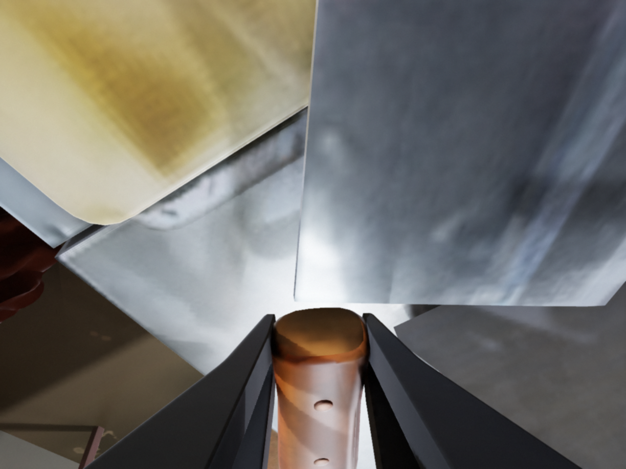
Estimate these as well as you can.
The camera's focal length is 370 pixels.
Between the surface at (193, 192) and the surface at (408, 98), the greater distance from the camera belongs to the surface at (193, 192).
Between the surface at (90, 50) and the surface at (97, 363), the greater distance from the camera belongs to the surface at (97, 363).
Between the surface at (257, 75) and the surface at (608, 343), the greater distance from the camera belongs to the surface at (608, 343).
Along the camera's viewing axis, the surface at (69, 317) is 125.1 cm out.
